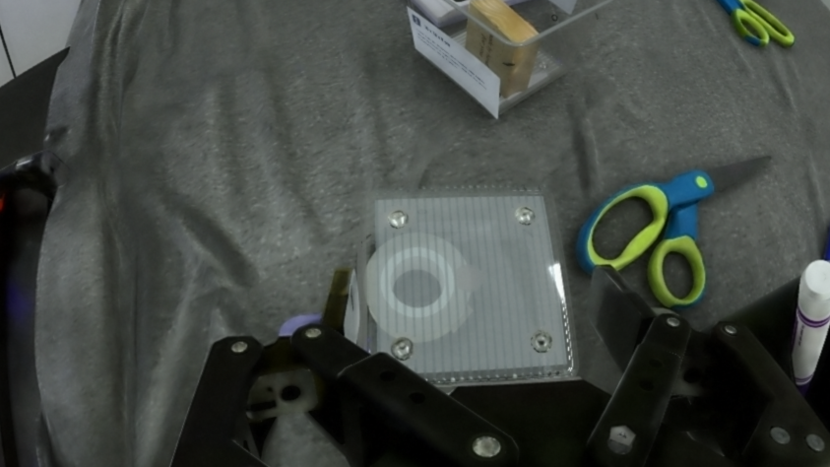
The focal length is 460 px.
Input: Are the jaws nearer the point at (776, 187) or the clear container at (482, 77)?
Options: the clear container at (482, 77) | the point at (776, 187)
Output: the clear container at (482, 77)
Input: The point at (711, 122) left of the gripper?
Options: Yes | No
Output: No
Input: What side-to-side motion aligns the claw with the point at (639, 1)?
Options: right 19.7 cm | left 19.7 cm
Output: right 19.7 cm
Input: As viewed from the wrist camera, by how much is the point at (711, 122) above or below the gripper's line?
Options: down 5.4 cm | up 5.4 cm
Output: up 5.4 cm
Input: Range to the point at (711, 122)?
Options: 18.9 cm | 28.7 cm | 43.6 cm
Output: 28.7 cm
Input: Given the gripper's current pointing direction, how far ahead of the fingertips is the point at (639, 1)?
Options: 26.1 cm | 40.5 cm
Output: 26.1 cm
